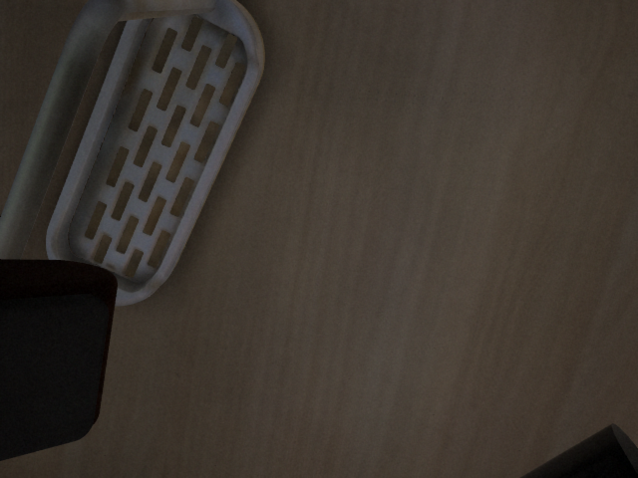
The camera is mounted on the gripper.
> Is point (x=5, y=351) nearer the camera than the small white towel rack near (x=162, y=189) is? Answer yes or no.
Yes
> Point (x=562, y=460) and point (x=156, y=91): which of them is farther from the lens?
point (x=156, y=91)
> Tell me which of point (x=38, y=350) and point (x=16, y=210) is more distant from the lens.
point (x=16, y=210)
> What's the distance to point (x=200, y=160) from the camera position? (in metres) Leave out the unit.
0.346
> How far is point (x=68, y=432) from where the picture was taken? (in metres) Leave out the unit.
0.097
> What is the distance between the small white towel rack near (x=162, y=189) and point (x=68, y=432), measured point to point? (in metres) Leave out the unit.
0.252
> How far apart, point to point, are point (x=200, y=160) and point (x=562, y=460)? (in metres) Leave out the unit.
0.269
